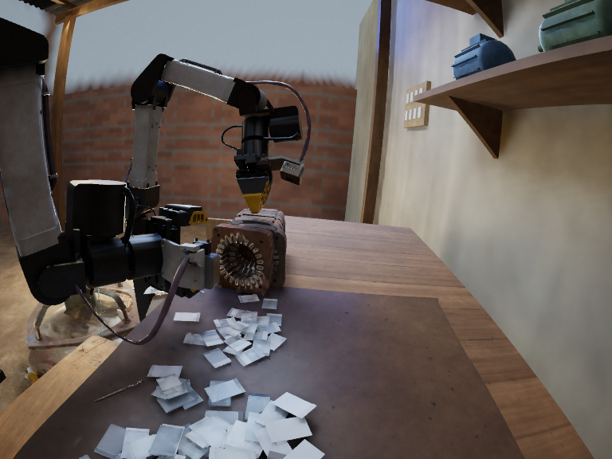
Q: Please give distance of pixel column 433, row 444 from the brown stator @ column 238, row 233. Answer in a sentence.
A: The actual distance between pixel column 433, row 444 and the brown stator @ column 238, row 233 is close to 44.2 cm.
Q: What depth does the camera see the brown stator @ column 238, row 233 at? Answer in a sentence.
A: Measured from the camera, the brown stator @ column 238, row 233 is 53.3 cm away.
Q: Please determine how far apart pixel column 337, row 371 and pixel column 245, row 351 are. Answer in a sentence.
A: The real-world distance between pixel column 337, row 371 and pixel column 245, row 351 is approximately 12.8 cm.
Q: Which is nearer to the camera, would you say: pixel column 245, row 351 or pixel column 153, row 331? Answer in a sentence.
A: Between pixel column 245, row 351 and pixel column 153, row 331, the one that comes first in depth is pixel column 153, row 331.
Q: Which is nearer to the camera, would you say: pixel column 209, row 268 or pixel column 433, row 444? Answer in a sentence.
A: Depth-wise, of pixel column 209, row 268 and pixel column 433, row 444, the nearer is pixel column 433, row 444.
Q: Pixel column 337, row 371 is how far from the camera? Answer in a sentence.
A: Relative to the camera, pixel column 337, row 371 sits at a depth of 37.0 cm.
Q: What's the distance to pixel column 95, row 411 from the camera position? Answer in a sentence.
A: Pixel column 95, row 411 appears at a camera distance of 23.5 cm.
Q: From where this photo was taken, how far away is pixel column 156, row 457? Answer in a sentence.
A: The range from the camera to pixel column 156, row 457 is 20.8 cm.
